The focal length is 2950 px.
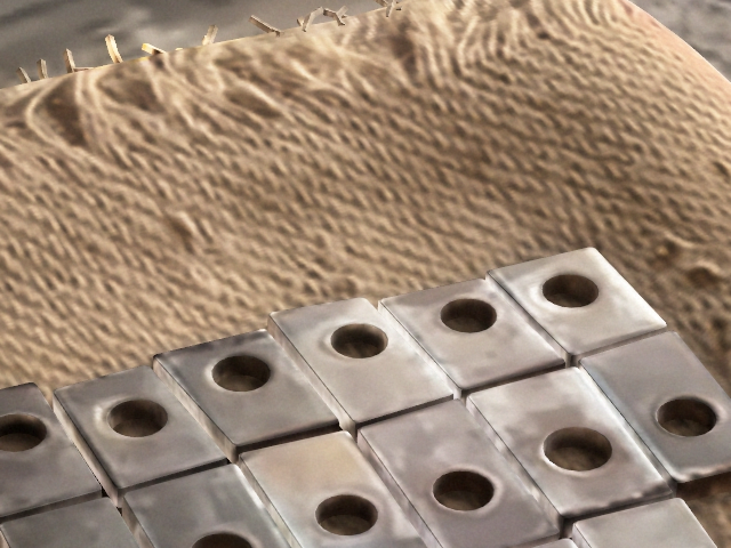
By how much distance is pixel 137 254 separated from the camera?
0.627m

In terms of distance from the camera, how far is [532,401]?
58.7cm

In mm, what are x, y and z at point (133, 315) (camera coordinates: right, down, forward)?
(-48, 9, 614)

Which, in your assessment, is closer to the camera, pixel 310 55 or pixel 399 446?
pixel 399 446

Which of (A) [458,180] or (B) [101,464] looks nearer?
(B) [101,464]

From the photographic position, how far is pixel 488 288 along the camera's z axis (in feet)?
2.025

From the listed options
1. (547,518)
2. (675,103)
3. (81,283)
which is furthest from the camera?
(675,103)

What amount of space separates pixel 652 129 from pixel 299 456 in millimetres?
133

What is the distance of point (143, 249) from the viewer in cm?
62.8

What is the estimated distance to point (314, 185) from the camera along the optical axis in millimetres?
646

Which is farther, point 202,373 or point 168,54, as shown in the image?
point 168,54

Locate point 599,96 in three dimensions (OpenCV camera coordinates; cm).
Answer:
(5.3, -4.0, 66.6)

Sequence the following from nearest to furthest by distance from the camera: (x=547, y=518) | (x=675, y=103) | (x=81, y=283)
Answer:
(x=547, y=518) → (x=81, y=283) → (x=675, y=103)

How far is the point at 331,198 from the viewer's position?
0.644 meters

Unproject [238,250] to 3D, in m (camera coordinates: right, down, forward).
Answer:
(-0.027, -0.005, 0.630)

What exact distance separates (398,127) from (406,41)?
0.105ft

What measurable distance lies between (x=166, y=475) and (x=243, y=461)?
0.015 m

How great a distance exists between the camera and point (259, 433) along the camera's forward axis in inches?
22.69

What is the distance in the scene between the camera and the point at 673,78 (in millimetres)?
674

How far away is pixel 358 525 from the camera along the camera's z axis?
1.848 ft

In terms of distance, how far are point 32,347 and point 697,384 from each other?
0.445 ft

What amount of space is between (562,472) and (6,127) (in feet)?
0.527

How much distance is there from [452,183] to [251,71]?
0.058 m
